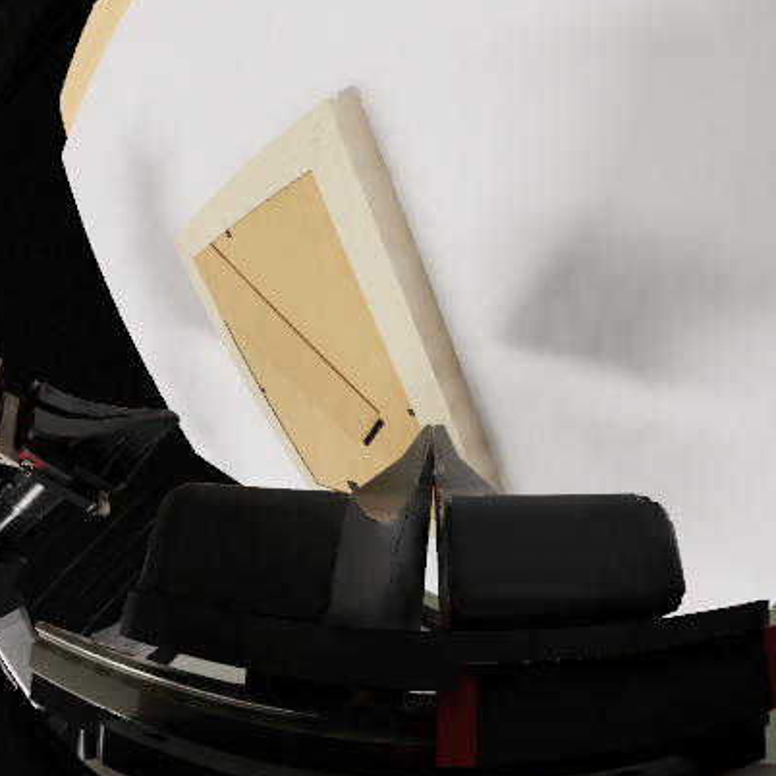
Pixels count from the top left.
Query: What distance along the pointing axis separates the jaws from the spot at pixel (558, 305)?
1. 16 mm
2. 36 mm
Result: 2
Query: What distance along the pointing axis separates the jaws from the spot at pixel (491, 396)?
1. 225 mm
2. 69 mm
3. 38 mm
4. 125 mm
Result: 3
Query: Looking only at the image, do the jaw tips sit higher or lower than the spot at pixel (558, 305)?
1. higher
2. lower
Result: 2
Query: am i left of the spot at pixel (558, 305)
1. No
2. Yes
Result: 2
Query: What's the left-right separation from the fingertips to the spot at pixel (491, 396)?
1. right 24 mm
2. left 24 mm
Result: 1
